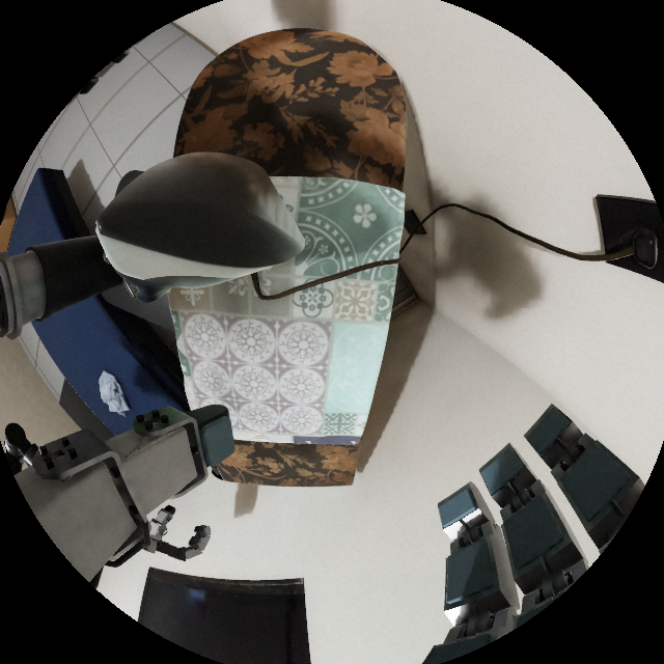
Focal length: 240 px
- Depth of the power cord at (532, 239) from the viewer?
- 20.8 cm
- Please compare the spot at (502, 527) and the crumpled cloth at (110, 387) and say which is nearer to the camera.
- the spot at (502, 527)
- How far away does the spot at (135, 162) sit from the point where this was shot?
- 79.0 cm
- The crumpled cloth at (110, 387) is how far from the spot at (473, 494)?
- 135.8 cm
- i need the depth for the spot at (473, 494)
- 9.7 cm
